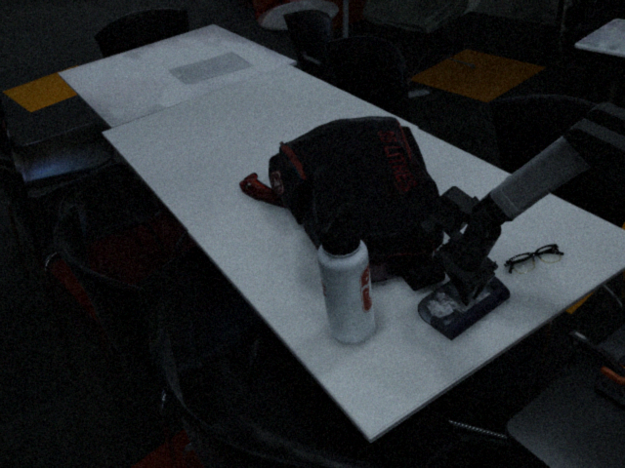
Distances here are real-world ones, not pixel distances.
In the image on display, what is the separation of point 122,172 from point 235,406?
1.280 meters

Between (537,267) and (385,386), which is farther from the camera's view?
(537,267)

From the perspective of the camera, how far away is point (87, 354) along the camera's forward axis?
88.13 inches

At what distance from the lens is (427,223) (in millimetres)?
1127

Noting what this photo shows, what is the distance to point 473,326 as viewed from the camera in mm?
1159

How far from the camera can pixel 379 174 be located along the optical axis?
1.374m

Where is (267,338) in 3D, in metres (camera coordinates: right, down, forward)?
(-0.165, 0.382, 2.194)

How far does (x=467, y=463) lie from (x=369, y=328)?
31.66 inches

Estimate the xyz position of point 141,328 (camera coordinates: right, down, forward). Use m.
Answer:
(-0.385, 0.212, 1.353)

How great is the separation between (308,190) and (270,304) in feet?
0.991

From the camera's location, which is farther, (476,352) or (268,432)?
(268,432)

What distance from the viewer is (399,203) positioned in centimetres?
129.6

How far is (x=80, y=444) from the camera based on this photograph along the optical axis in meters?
1.921

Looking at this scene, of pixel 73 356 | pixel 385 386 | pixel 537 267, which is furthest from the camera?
pixel 73 356

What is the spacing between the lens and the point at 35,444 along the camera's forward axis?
1942 mm

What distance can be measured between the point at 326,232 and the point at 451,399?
3.651 ft

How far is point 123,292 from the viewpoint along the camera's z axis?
4.270 ft
